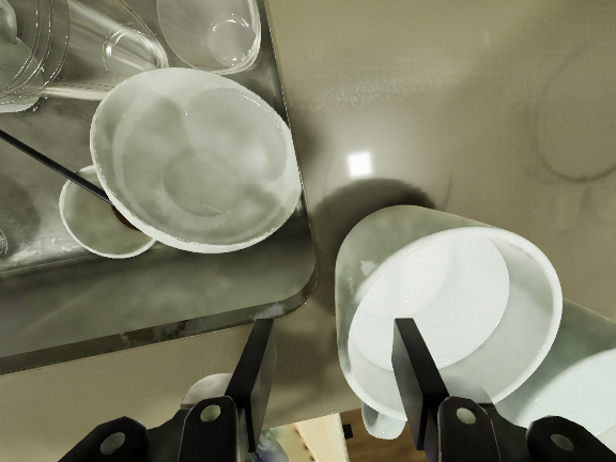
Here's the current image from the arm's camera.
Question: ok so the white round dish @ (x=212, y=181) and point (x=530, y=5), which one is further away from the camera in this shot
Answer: It's the white round dish @ (x=212, y=181).

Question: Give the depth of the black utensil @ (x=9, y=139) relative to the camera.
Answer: 253 mm or so.

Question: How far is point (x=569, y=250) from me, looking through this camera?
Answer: It's roughly 178 mm from the lens.

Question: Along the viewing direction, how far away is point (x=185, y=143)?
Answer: I'd estimate 294 mm.

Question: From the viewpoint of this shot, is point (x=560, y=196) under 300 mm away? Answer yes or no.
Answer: Yes.

